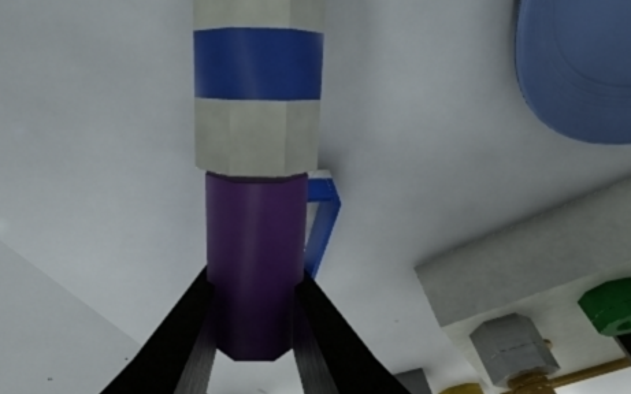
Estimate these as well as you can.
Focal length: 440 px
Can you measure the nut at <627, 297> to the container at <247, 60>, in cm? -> My estimate is 28 cm.
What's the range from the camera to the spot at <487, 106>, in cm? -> It's 22 cm away.
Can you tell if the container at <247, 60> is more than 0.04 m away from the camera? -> Yes.
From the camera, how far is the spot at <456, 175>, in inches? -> 10 in.
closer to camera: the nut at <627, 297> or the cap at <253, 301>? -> Going with the cap.
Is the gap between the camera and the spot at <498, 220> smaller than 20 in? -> Yes.
